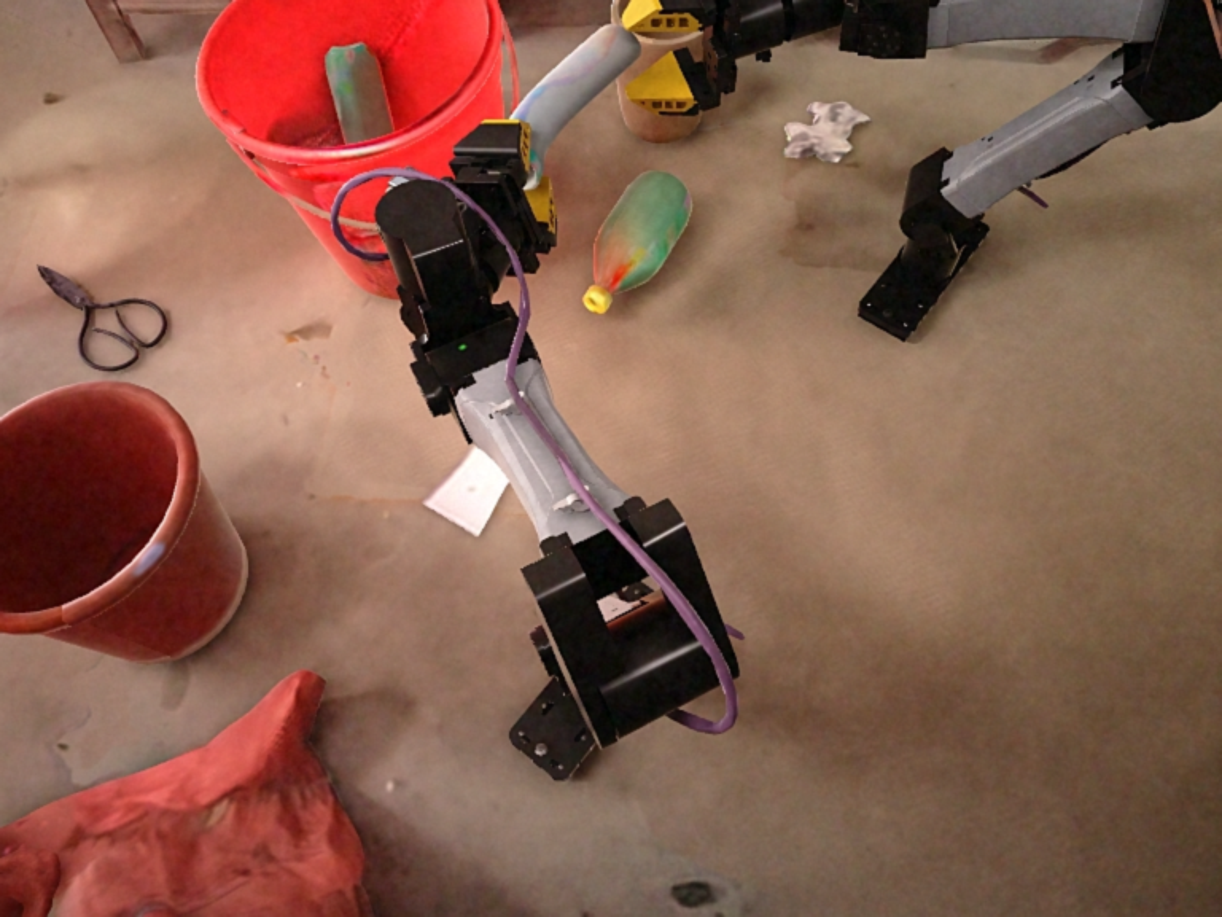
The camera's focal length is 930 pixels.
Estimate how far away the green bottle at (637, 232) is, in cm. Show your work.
Physical size ≈ 8.4 cm
Edge pixels: (609, 213), (668, 252)
Apparent size = √((668 − 609)² + (252 − 213)²) = 71 px
Distance = focal length × physical size / apparent size = 930 × 8.4 / 71 = 110.0 cm
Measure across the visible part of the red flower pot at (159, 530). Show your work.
Physical size ≈ 26.3 cm
Edge pixels: (124, 382), (124, 660)
Apparent size = 660 − 382 = 278 px
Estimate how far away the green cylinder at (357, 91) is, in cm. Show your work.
Physical size ≈ 6.2 cm
Edge pixels: (332, 98), (384, 85)
Apparent size = √((384 − 332)² + (98 − 85)²) = 54 px
Distance = focal length × physical size / apparent size = 930 × 6.2 / 54 = 106.8 cm
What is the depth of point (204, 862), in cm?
79.7
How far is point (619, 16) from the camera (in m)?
1.14
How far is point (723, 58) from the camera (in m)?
0.83
